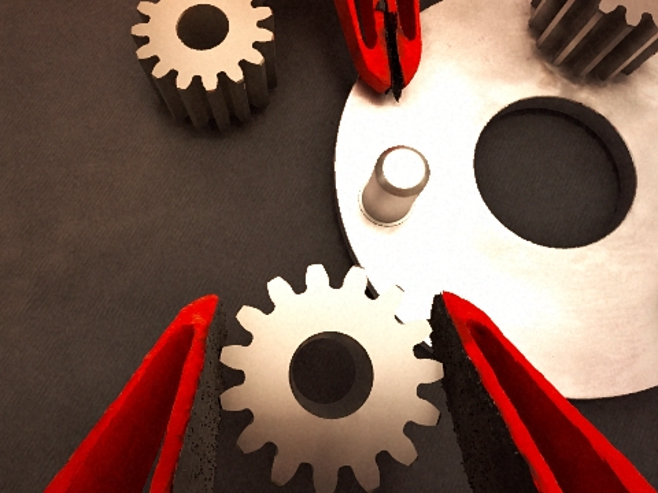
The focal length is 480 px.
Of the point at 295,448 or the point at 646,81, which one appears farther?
the point at 646,81

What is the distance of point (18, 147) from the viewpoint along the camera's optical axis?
0.155 m

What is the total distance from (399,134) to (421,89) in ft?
0.058

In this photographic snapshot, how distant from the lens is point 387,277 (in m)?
0.145

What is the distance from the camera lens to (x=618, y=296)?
5.82 inches

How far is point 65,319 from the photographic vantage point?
0.473 ft

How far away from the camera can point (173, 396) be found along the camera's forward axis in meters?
0.087

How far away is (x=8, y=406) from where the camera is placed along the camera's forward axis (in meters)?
0.138

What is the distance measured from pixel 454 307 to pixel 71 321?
11.5 centimetres

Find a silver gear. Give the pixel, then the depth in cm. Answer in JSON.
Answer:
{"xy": [370, 401], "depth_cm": 8.8}

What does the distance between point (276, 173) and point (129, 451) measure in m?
0.104

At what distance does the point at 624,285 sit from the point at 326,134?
10.2 cm

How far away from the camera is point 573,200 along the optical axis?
0.163 metres

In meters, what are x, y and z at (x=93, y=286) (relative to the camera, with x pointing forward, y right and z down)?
(0.147, -0.073, 0.013)

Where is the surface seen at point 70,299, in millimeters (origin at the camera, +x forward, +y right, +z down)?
(146, -80, 16)

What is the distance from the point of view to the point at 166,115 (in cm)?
16.1

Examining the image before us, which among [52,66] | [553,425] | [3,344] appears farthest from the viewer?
[52,66]

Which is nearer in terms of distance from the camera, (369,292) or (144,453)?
(144,453)
